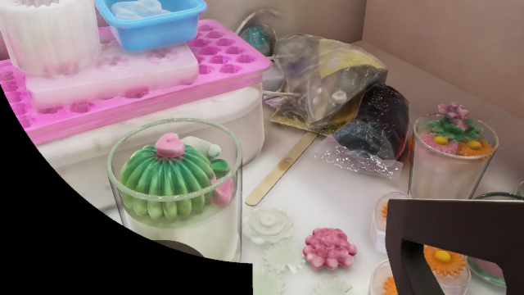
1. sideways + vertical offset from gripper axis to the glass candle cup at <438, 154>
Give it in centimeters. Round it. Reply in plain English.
The gripper should go 13 cm right and 3 cm down.
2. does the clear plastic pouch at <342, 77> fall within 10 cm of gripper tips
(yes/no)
no
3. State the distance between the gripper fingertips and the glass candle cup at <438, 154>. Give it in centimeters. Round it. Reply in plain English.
Approximately 23 cm.
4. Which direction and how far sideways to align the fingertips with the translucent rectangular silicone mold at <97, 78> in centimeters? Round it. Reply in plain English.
My estimate is 10 cm left.
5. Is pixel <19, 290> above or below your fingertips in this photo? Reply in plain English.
In the photo, pixel <19, 290> is below the fingertips.
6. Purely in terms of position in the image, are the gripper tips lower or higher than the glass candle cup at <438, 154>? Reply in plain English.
In the image, the gripper tips appear lower than the glass candle cup at <438, 154>.
